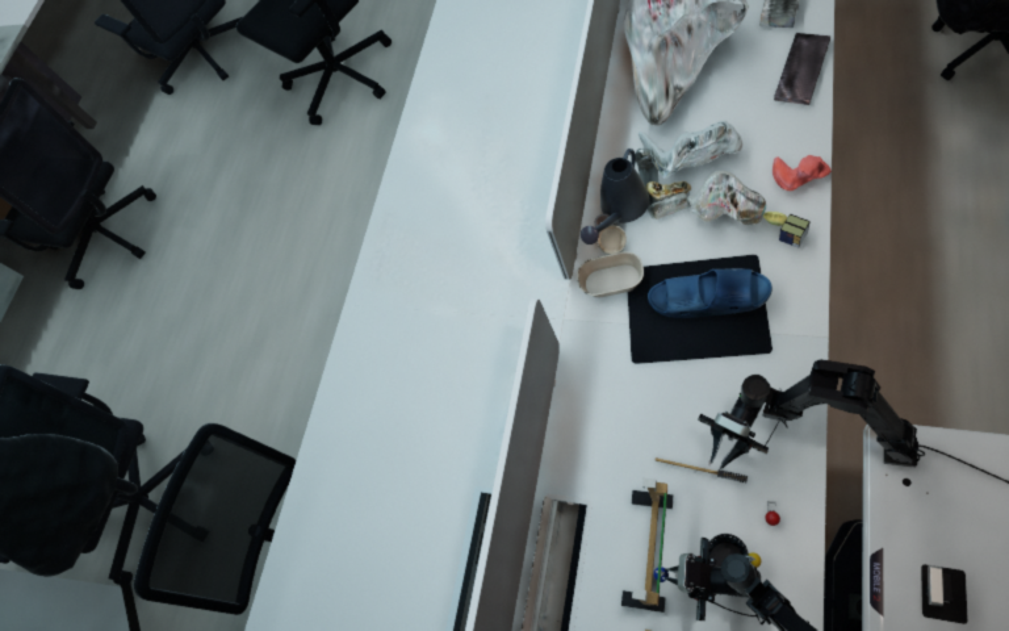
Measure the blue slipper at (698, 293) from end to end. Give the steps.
Real size ≈ 32.8 cm
Opposite edges: (647, 299), (772, 286)
Size in pixels = √((772 - 647)² + (299 - 286)²) = 126 px
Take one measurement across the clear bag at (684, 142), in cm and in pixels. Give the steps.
Real size ≈ 29.1 cm
Opposite edges: (636, 161), (731, 125)
Size in pixels = √((731 - 636)² + (161 - 125)²) = 102 px
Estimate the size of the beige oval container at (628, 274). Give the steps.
Real size ≈ 18.9 cm
Opposite edges: (578, 281), (643, 268)
Size in pixels = √((643 - 578)² + (281 - 268)²) = 66 px
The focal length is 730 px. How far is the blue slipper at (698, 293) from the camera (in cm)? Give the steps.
Distance from the camera = focal length × real size / size in pixels = 730 × 32.8 / 126 = 190.0 cm
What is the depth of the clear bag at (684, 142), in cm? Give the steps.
Distance from the camera = focal length × real size / size in pixels = 730 × 29.1 / 102 = 208.3 cm
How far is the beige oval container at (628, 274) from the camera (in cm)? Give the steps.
Distance from the camera = focal length × real size / size in pixels = 730 × 18.9 / 66 = 209.0 cm
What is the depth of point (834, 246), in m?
2.79
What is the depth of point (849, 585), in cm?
217.4
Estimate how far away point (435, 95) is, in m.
2.63
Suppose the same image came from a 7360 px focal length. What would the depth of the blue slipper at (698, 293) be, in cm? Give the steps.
Distance from the camera = focal length × real size / size in pixels = 7360 × 32.8 / 126 = 1915.9 cm
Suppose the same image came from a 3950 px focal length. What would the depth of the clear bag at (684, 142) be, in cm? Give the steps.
Distance from the camera = focal length × real size / size in pixels = 3950 × 29.1 / 102 = 1126.9 cm
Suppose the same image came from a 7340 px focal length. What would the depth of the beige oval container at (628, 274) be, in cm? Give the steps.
Distance from the camera = focal length × real size / size in pixels = 7340 × 18.9 / 66 = 2101.9 cm
